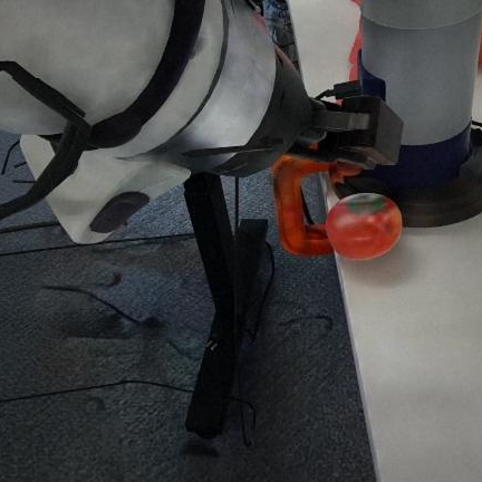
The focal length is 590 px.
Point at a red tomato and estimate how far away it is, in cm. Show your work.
Location: (375, 230)
Edge pixels: (325, 226), (401, 226)
Span in the image = 401 - 325 = 76 px
Physical span: about 5.9 cm
Depth = focal length * physical span / span in the image = 590 * 5.9 / 76 = 45.8 cm
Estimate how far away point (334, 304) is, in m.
1.408
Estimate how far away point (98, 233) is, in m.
0.279
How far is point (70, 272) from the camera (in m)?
1.617
